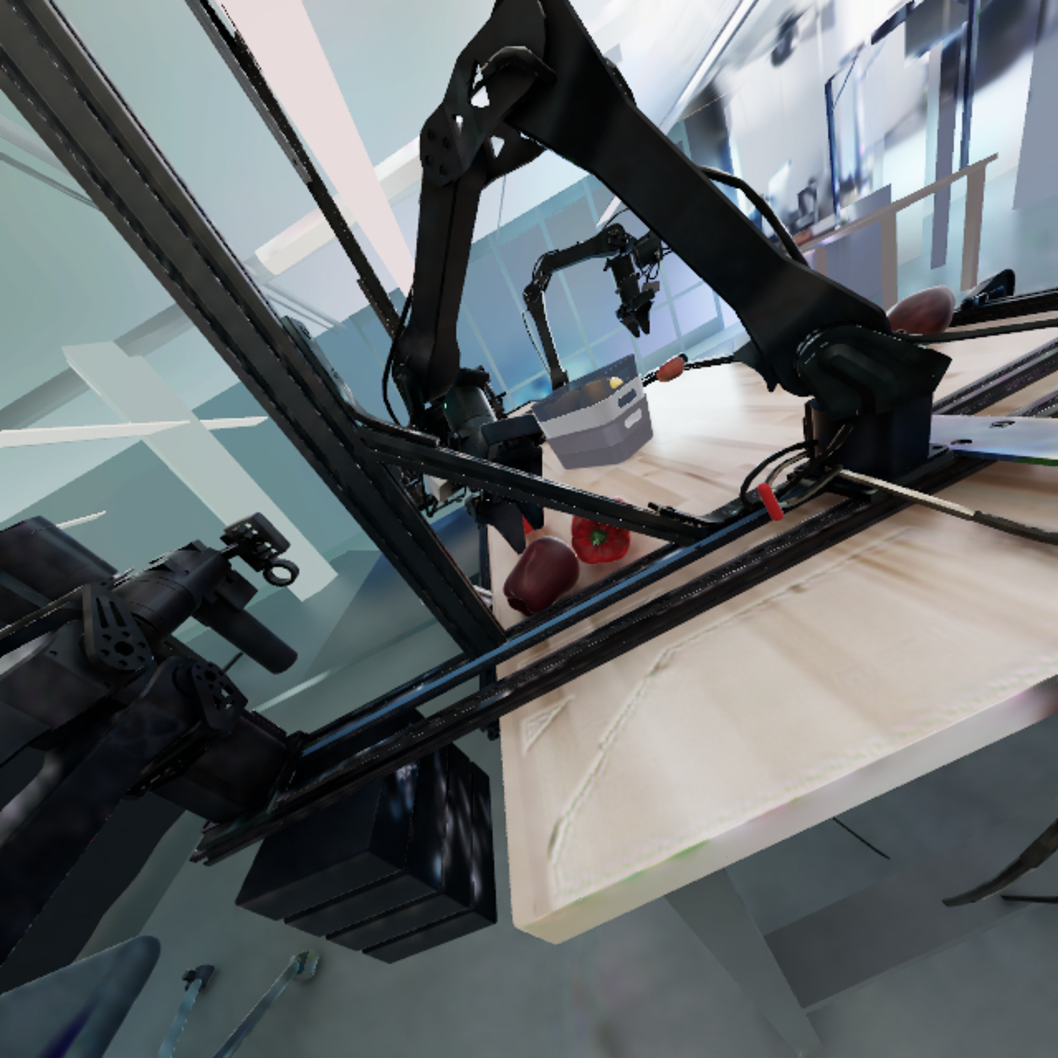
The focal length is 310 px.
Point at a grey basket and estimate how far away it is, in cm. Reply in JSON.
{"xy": [574, 392], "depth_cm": 54.6}
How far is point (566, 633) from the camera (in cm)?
29.4
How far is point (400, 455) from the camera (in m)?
0.225
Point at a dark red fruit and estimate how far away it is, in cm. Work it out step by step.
Position in the image: (543, 571)
Edge pixels: (510, 606), (570, 547)
Size in pixels = √((570 − 510)² + (606 − 547)²) = 84 px
Actual size ≈ 8.7 cm
Distance = focal length × actual size / size in pixels = 310 × 8.7 / 84 = 32.1 cm
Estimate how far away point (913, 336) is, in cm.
20.9
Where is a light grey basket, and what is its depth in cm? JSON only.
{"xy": [567, 424], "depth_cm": 60.6}
